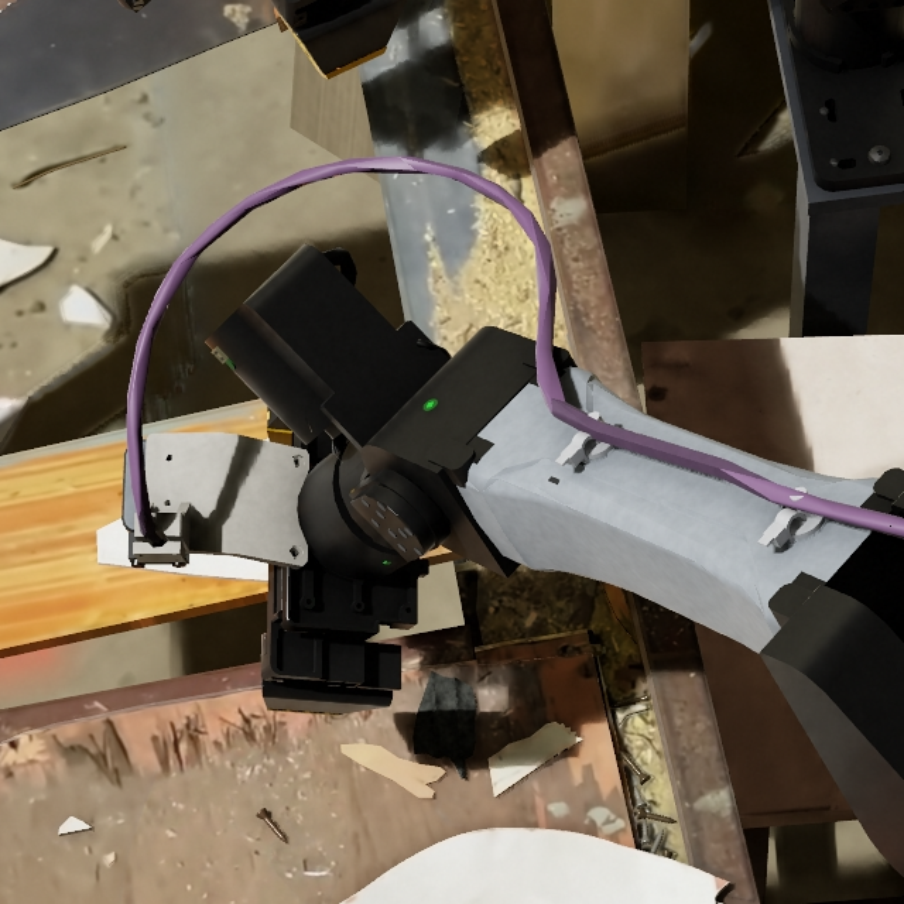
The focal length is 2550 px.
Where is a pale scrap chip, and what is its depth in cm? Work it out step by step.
Pixel: (547, 746)
Opposite edges: (491, 778), (568, 727)
Size in the image = √((568 - 491)² + (778 - 727)²) = 92 px
Actual size ≈ 4.5 cm
Depth = focal length × actual size / size in the image = 2550 × 4.5 / 92 = 124.7 cm
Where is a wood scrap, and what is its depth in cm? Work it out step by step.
Pixel: (380, 763)
Opposite edges: (341, 751), (430, 783)
Size in the image = √((430 - 341)² + (783 - 751)²) = 95 px
Actual size ≈ 4.7 cm
Depth = focal length × actual size / size in the image = 2550 × 4.7 / 95 = 126.2 cm
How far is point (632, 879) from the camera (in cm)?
118.2
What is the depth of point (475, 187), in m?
1.02
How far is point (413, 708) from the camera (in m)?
1.25
